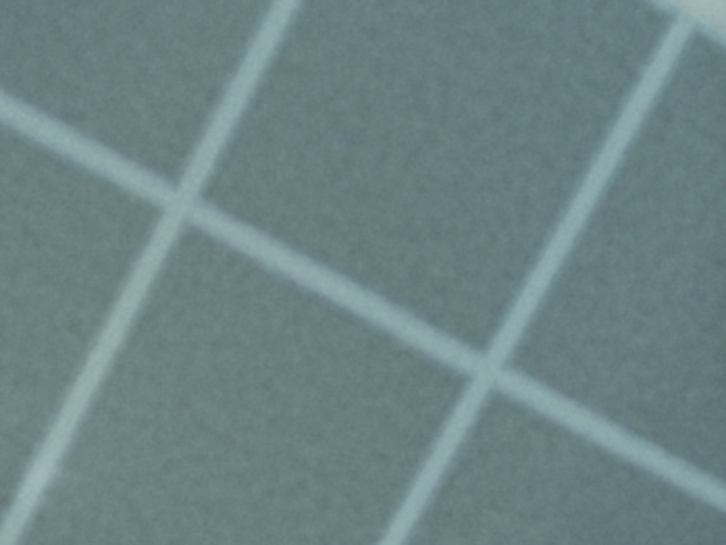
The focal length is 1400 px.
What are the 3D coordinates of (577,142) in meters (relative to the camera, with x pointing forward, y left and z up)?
(0.158, -0.024, 0.015)

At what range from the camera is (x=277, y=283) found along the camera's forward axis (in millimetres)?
162

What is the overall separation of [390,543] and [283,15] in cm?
6.2

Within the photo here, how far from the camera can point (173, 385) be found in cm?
16.4

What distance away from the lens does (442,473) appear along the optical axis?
0.16 meters

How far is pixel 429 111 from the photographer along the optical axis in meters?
0.16

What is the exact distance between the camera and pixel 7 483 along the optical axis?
166 millimetres

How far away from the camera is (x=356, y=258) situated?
0.16 meters

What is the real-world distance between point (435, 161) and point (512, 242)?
1.3 cm

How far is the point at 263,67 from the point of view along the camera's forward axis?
159 millimetres

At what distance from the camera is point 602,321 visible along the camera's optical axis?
161mm

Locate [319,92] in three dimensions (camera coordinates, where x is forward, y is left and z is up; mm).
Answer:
(159, 5, 20)

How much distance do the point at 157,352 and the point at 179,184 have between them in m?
0.02

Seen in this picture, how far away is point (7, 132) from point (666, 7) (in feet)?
0.24

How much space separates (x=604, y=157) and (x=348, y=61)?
3.1 cm

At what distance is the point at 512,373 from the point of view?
162 mm

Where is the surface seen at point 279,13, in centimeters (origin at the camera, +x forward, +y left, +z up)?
(15.8, 0.9, 2.8)

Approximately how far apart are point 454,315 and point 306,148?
0.03 m
